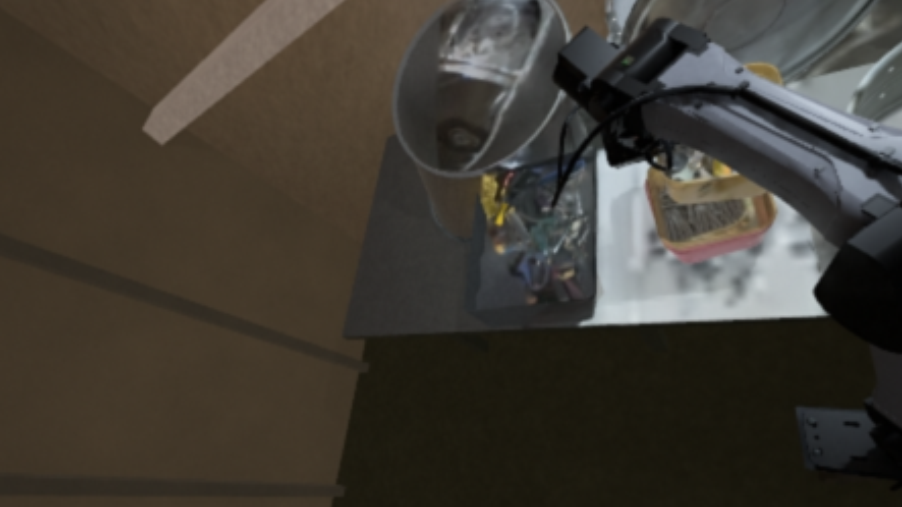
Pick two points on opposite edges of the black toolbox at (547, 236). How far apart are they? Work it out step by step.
Actual size ≈ 26.3 cm
Edges: (472, 235), (596, 238)
Size in the image = √((596 − 472)² + (238 − 235)²) = 124 px
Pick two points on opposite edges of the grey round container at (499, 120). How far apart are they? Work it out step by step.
Actual size ≈ 51.8 cm
Edges: (448, 0), (534, 199)
Size in the image = √((534 − 448)² + (199 − 0)²) = 217 px
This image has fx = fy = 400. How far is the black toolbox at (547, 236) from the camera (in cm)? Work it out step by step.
Depth = focal length × actual size ÷ size in the image = 400 × 26.3 ÷ 124 = 84.8 cm
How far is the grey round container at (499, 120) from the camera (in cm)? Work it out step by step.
Depth = focal length × actual size ÷ size in the image = 400 × 51.8 ÷ 217 = 95.5 cm
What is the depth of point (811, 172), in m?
0.257
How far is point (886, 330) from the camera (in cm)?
26.9
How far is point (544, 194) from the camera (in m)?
0.894
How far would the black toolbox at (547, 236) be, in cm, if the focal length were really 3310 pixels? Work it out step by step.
Depth = focal length × actual size ÷ size in the image = 3310 × 26.3 ÷ 124 = 702.0 cm
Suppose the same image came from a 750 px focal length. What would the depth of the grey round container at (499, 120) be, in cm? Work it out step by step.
Depth = focal length × actual size ÷ size in the image = 750 × 51.8 ÷ 217 = 179.0 cm
